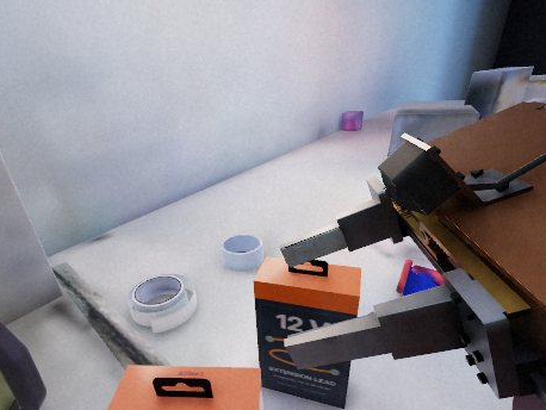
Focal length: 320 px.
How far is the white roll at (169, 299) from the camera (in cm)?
59.8
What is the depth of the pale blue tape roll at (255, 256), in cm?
67.9
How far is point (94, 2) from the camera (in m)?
0.75
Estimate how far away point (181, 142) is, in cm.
105.0
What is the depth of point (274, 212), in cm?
94.1
